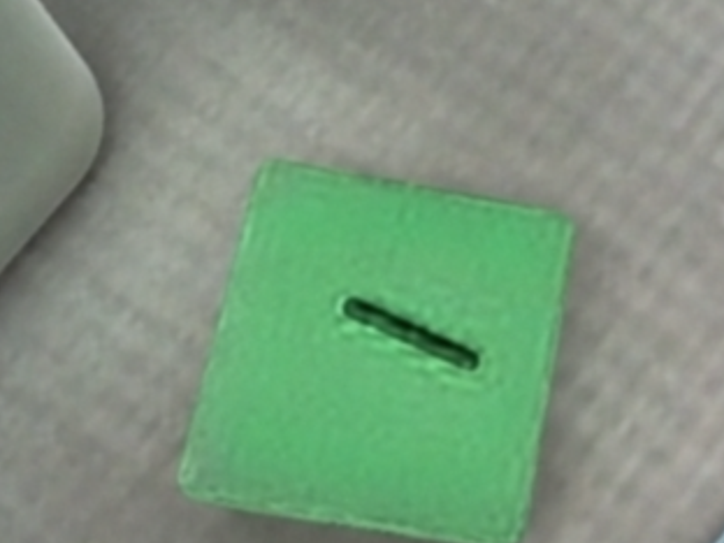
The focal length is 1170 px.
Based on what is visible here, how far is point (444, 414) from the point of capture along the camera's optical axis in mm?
242

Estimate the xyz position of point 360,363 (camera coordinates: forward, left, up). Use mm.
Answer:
(247, 0, -19)

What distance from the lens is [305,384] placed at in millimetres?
247

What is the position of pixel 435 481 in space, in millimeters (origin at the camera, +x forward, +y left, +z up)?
(239, -15, -43)

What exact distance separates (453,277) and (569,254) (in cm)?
2.5

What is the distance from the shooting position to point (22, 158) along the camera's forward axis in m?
0.296

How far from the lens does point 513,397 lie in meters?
0.241

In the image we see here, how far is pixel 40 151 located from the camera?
301 mm

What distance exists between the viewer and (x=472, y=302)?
0.247 meters

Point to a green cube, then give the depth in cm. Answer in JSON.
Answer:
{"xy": [377, 337], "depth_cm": 24.8}

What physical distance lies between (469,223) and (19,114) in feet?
0.368

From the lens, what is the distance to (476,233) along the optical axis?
25.1cm

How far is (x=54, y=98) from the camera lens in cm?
29.4

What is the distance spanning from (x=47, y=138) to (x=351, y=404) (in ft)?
0.369
